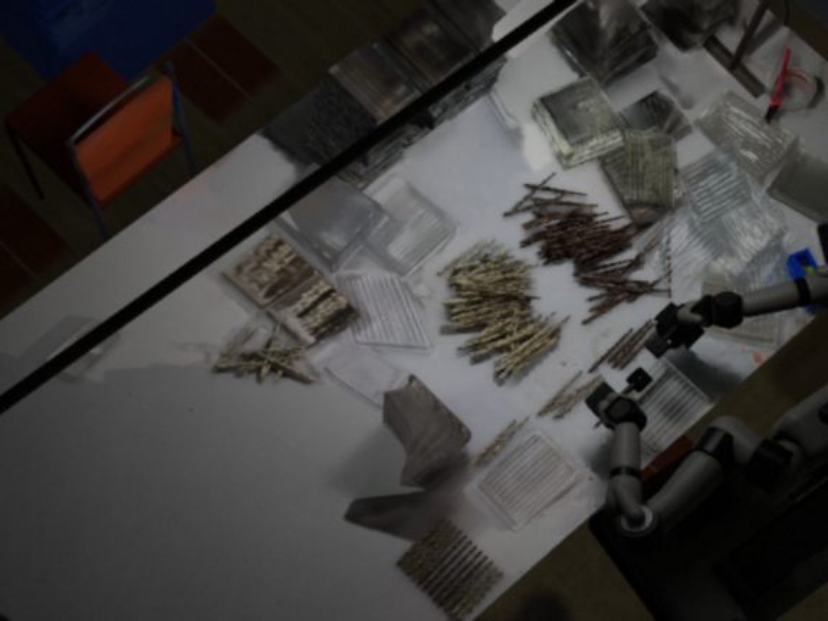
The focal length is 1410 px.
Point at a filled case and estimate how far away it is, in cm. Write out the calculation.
Pixel: (279, 272)
Edges: (240, 296), (296, 252)
Apparent size = √((296 - 240)² + (296 - 252)²) = 71 px
Physical size ≈ 16.7 cm
Depth = focal length · physical size / apparent size = 1410 · 16.7 / 71 = 331.6 cm
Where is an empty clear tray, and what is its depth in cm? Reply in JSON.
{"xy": [374, 325], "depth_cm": 330.4}
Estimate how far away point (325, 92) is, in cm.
324.9
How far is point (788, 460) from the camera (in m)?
2.71
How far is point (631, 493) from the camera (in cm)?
274.5
